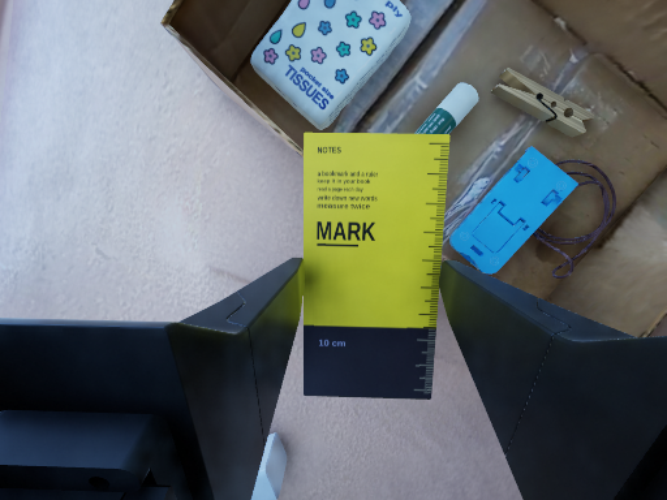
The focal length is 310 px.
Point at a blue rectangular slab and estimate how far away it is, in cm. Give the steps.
Position in the image: (500, 225)
Opposite edges: (466, 260), (554, 164)
Size in pixels = √((554 - 466)² + (260 - 164)²) = 130 px
Physical size ≈ 7.8 cm
Depth = focal length · physical size / size in pixels = 310 · 7.8 / 130 = 18.6 cm
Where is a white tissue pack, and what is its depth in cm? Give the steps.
Position in the image: (292, 57)
Opposite edges: (288, 5), (371, 75)
Size in pixels = √((371 - 288)² + (75 - 5)²) = 109 px
Physical size ≈ 5.7 cm
Depth = focal length · physical size / size in pixels = 310 · 5.7 / 109 = 16.2 cm
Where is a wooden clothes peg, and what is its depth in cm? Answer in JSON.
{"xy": [533, 103], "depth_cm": 18.3}
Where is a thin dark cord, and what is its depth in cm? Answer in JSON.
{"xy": [606, 214], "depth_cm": 19.6}
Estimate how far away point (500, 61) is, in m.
0.193
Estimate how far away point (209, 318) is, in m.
0.063
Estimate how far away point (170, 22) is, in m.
0.131
